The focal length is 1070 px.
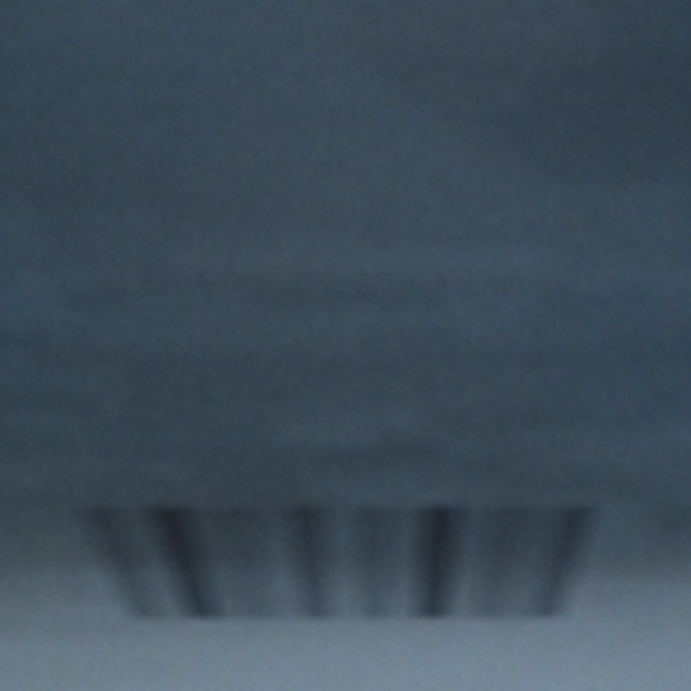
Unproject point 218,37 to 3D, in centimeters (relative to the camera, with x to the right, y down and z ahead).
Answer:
(-0.3, -0.8, 2.8)

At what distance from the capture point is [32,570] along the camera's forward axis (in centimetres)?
5.7

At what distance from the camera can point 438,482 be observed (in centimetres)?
4.8

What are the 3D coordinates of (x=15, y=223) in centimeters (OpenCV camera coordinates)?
(-1.1, -0.4, 3.5)

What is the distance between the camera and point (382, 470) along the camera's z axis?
0.048m

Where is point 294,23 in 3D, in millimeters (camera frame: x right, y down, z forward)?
(-1, -9, 28)

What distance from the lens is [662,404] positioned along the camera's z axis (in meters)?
0.043

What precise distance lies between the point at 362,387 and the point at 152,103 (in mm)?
16

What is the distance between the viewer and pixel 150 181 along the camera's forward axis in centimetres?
3.3

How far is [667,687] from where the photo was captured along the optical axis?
7.0 cm

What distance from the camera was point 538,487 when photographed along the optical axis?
0.159 ft

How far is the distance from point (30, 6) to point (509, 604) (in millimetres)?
43

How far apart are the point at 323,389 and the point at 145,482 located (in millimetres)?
11

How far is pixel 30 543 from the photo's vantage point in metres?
0.054

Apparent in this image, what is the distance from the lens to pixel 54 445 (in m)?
0.046

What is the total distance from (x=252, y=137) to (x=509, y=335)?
1.3 cm
